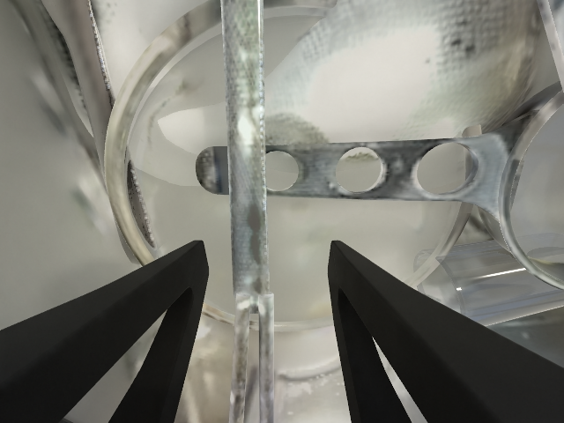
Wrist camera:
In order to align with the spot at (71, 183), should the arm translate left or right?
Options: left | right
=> left
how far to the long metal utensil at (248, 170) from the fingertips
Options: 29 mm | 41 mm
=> 29 mm
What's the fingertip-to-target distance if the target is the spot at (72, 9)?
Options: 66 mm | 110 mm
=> 110 mm
